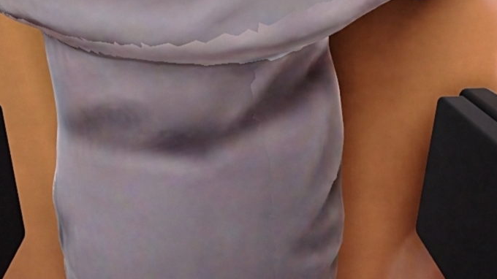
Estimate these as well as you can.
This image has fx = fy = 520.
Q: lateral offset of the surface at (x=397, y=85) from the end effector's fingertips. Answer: right by 1.2in
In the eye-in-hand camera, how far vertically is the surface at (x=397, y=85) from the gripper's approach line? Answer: up by 0.3in
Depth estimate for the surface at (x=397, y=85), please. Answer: 3.4in
